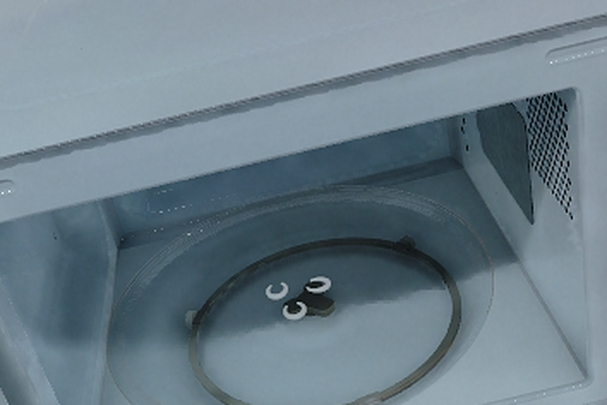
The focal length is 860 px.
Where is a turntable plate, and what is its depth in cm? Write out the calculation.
Pixel: (386, 292)
Endpoints: (108, 362), (491, 266)
Apparent size = √((491 - 108)² + (362 - 266)²) = 395 px
Real size ≈ 25.0 cm
Depth = focal length × real size / apparent size = 860 × 25.0 / 395 = 54.4 cm
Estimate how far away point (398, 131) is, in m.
0.685
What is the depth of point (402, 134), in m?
0.685
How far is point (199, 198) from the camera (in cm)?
68.3
